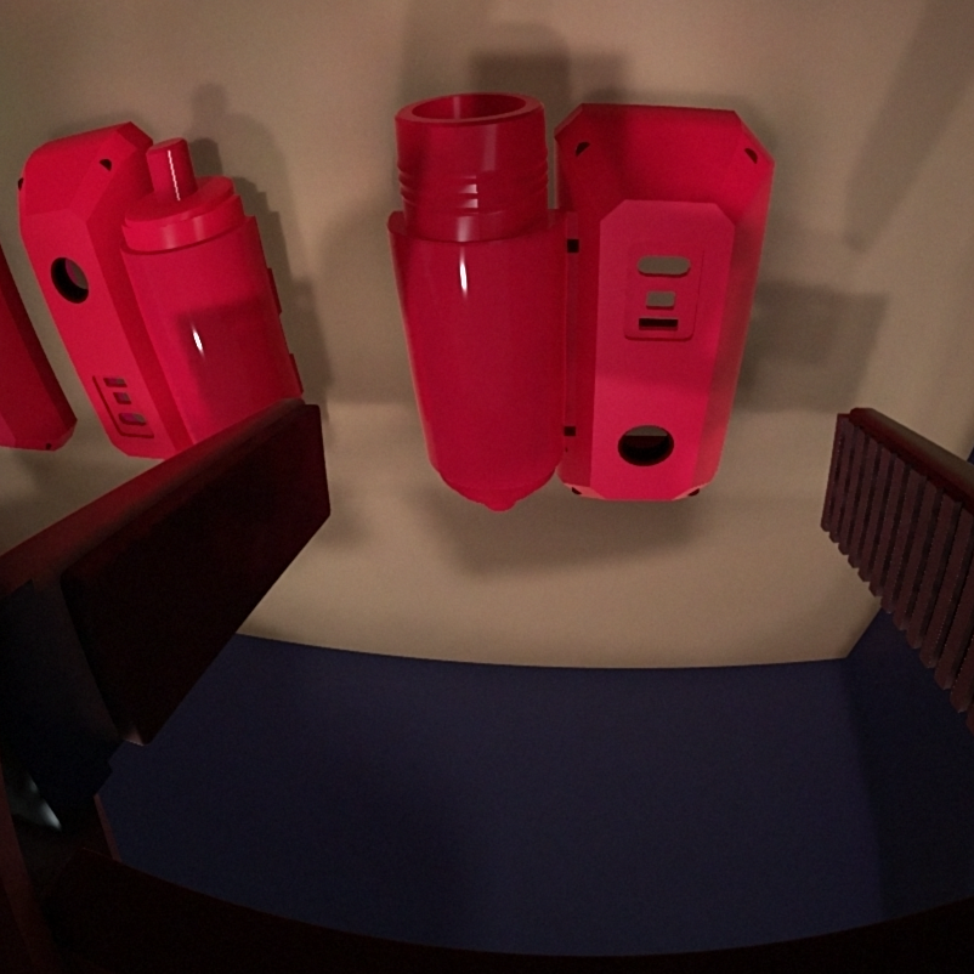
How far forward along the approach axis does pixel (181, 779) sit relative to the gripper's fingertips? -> About 3.1 cm
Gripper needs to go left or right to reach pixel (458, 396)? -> Left
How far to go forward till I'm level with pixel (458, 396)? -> About 0.8 cm
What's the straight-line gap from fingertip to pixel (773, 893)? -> About 18.1 cm
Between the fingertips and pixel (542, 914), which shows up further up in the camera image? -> The fingertips
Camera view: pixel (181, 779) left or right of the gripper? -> Left
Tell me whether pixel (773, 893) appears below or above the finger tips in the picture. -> Below
